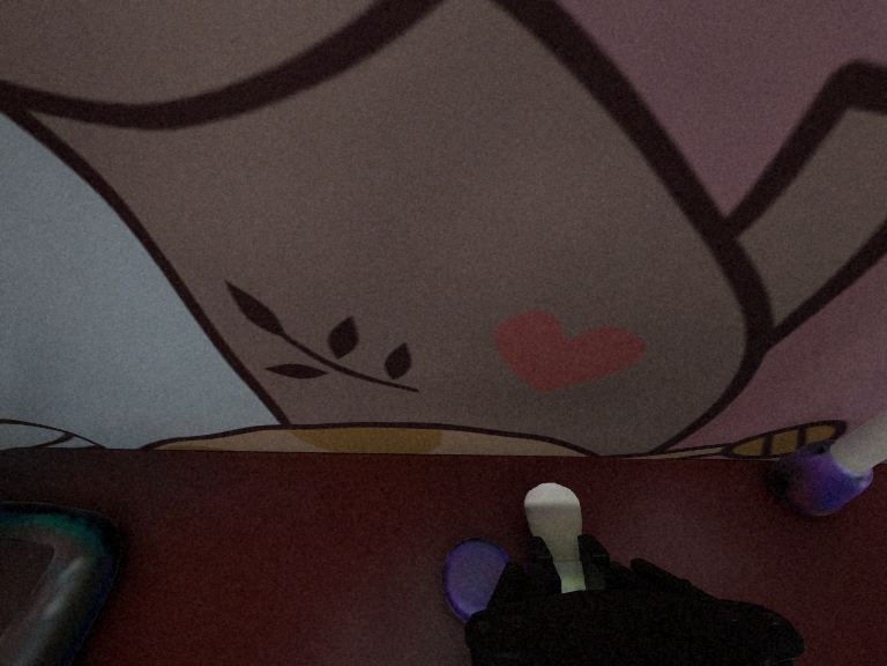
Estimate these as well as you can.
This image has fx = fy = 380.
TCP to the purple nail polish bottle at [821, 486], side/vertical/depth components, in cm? 14.3 cm to the right, then 2.4 cm up, then 2.5 cm forward
